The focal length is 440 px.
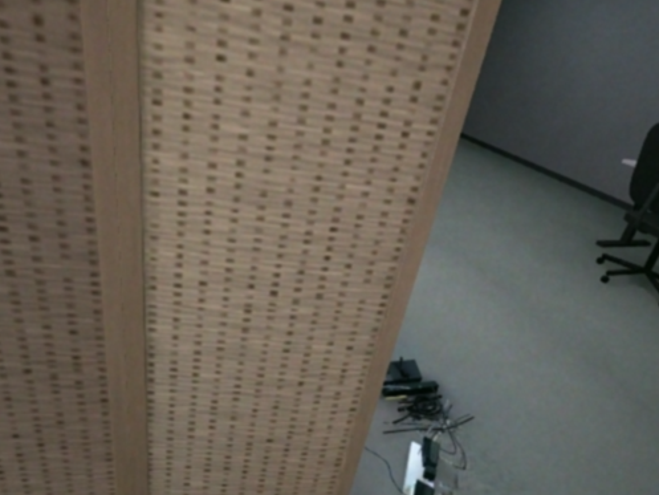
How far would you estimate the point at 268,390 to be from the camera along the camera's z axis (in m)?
0.880

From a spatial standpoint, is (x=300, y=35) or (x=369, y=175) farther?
(x=369, y=175)

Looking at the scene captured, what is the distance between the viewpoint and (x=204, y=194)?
2.250ft

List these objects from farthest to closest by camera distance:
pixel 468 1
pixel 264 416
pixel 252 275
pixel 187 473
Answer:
1. pixel 187 473
2. pixel 264 416
3. pixel 252 275
4. pixel 468 1

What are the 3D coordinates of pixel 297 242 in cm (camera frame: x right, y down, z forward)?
(-5.3, -0.9, 74.0)

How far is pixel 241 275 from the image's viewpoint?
756 millimetres

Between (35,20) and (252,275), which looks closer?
(35,20)

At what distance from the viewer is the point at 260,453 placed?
960 mm

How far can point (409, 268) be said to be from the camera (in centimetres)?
78.7

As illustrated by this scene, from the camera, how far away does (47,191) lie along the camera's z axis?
0.655m

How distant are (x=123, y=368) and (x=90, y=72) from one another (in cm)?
51.2

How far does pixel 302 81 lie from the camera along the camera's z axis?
629 millimetres

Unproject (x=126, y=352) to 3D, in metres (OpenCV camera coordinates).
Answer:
(-0.366, 0.189, 0.795)

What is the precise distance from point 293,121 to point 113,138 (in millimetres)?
257

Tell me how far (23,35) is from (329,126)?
414mm

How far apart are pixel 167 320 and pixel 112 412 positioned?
0.785ft

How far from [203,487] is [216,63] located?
0.897 m

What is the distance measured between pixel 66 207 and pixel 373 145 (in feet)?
1.572

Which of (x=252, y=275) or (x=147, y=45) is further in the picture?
(x=252, y=275)

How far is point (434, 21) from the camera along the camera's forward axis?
0.623m

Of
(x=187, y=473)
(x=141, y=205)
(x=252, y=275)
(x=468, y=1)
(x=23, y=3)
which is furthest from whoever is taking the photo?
(x=187, y=473)

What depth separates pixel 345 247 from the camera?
76.0 centimetres

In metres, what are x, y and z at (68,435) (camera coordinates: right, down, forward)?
(-0.521, 0.375, 0.880)
